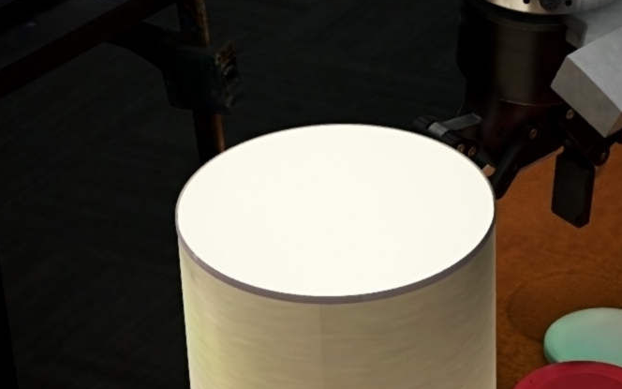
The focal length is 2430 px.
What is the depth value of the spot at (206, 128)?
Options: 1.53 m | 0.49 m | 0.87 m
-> 1.53 m
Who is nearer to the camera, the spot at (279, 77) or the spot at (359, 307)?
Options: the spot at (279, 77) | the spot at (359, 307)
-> the spot at (359, 307)
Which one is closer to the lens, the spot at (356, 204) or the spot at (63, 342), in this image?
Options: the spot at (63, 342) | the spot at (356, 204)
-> the spot at (356, 204)
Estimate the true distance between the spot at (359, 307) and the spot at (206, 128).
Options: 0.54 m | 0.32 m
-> 0.54 m
